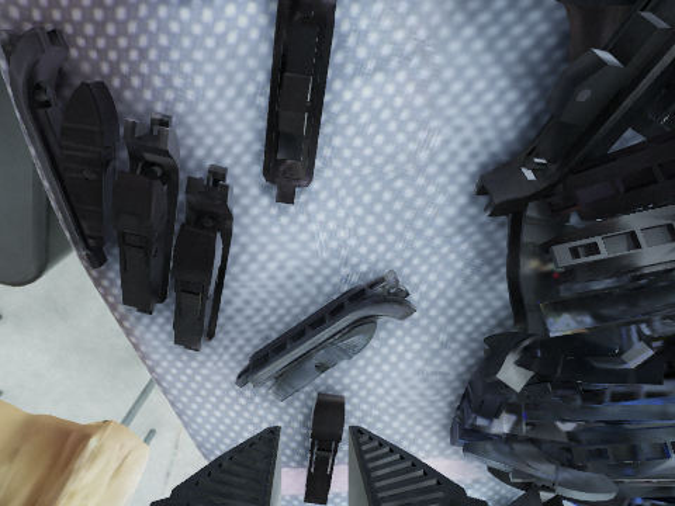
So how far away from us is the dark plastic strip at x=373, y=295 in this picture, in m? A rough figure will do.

0.16 meters

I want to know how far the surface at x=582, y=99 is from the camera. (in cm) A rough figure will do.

11 centimeters

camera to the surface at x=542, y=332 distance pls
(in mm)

139 millimeters

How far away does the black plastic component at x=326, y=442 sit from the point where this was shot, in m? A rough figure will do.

0.19 meters

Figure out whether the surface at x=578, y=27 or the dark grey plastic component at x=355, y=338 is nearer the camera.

The surface at x=578, y=27

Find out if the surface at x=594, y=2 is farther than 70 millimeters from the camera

Yes

